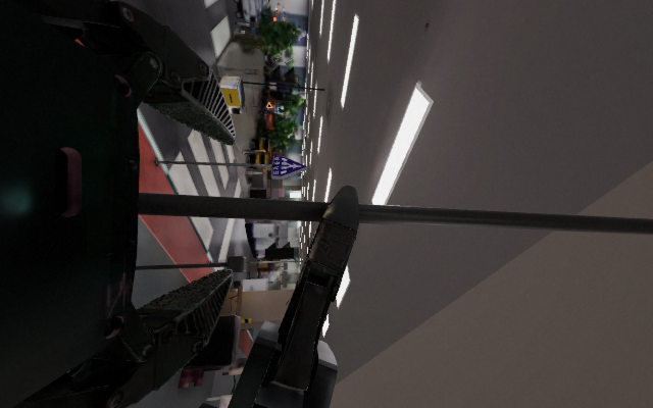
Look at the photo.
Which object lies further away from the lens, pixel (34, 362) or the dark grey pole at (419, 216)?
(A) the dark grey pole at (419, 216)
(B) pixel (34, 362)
(A)
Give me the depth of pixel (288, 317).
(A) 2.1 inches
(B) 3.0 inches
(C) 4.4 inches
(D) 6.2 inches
(D)
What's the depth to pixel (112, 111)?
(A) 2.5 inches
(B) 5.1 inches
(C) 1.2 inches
(A)
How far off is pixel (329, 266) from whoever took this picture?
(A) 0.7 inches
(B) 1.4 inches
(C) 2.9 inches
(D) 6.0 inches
(D)
